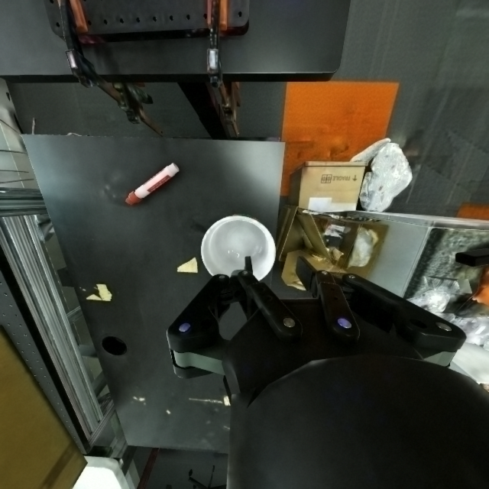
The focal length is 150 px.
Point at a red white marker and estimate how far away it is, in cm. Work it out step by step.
Location: (143, 193)
Edges: (136, 196), (177, 166)
Size in pixels = sqrt((177 - 136)^2 + (196 - 166)^2) = 51 px
Physical size ≈ 9.8 cm
Depth = focal length * physical size / size in pixels = 150 * 9.8 / 51 = 28.8 cm
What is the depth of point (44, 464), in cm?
36.5
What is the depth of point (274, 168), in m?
0.280
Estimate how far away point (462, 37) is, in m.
0.748
